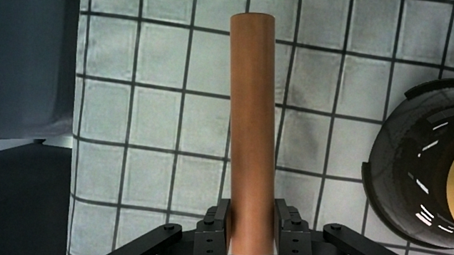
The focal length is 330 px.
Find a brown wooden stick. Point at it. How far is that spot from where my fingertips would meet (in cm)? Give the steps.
Where the fingertips would meet: pixel (252, 217), depth: about 19.8 cm
Brown wooden stick: pixel (260, 150), depth: about 18.1 cm
Ahead = object depth - fingertip depth = 18.1 - 19.8 = -1.7 cm
Right of the fingertips: about 0.5 cm
Down from the fingertips: about -4.3 cm
Straight-line distance = sqrt(ahead^2 + right^2 + down^2) = sqrt((-1.7)^2 + 0.5^2 + (-4.3)^2) = 4.7 cm
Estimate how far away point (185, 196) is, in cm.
25.4
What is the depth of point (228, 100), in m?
0.248
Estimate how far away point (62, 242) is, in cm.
46.8
